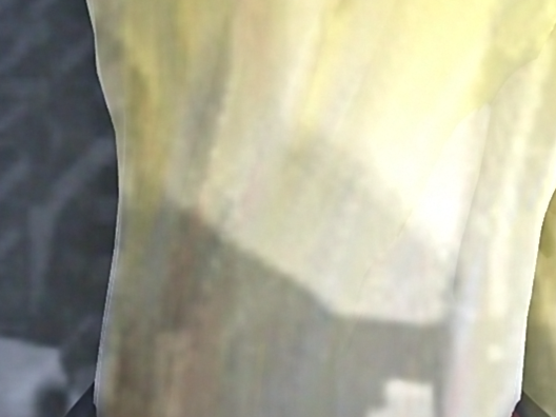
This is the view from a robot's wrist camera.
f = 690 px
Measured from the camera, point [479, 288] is 0.108 metres away.
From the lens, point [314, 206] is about 0.099 metres away.
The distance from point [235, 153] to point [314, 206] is 0.015 metres.
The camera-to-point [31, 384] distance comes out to 0.173 metres.
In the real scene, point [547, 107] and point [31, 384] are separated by 0.138 metres, point to point.
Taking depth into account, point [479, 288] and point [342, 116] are 0.035 metres apart.
